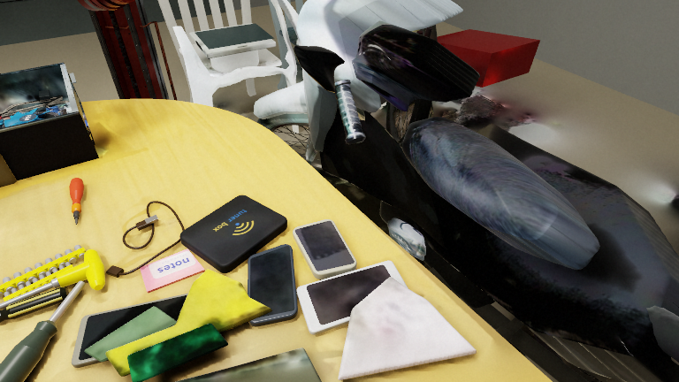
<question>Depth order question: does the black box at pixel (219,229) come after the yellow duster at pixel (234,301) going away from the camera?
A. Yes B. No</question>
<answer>A. Yes</answer>
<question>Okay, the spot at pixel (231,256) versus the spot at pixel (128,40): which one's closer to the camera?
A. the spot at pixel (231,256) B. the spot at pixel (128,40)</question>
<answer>A. the spot at pixel (231,256)</answer>
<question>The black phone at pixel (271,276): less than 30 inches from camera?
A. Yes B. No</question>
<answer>A. Yes</answer>
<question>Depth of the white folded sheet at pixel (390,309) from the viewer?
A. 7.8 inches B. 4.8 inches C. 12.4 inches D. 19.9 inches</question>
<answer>D. 19.9 inches</answer>
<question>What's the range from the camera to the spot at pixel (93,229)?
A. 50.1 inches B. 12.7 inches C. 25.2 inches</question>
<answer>C. 25.2 inches</answer>
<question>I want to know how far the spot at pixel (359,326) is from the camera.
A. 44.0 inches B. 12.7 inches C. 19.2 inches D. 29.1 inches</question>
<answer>C. 19.2 inches</answer>
